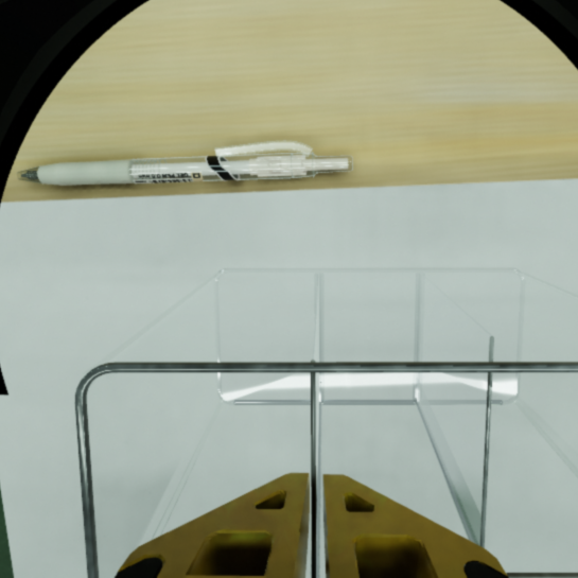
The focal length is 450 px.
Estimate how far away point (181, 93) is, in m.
0.199
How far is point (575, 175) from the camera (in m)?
0.199
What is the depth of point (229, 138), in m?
0.201
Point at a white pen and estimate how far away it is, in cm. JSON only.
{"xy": [95, 174], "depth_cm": 19.4}
